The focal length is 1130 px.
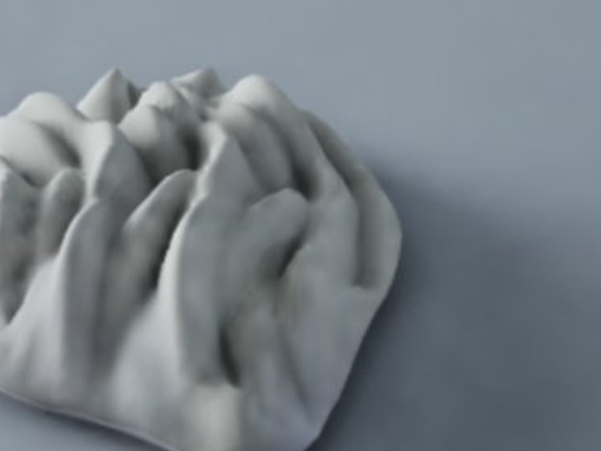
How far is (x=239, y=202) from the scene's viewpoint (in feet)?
1.034

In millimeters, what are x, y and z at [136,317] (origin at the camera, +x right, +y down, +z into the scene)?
(-43, 24, 297)

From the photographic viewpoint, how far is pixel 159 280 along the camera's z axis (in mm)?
294

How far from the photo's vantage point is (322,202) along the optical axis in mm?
328

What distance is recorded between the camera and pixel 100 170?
1.003 feet

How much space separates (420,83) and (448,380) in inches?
5.96

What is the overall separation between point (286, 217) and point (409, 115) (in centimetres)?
12.3

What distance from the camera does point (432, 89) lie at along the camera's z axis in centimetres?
43.9

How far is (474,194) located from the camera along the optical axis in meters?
0.391

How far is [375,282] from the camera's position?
34.5cm

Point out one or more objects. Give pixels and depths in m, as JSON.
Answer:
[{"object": "crumpled rag", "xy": [272, 265], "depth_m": 0.311}]

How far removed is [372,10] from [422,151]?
9.8cm

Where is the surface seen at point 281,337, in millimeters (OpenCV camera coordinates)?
(-5, 29, 299)

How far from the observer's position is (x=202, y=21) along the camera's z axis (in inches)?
18.74
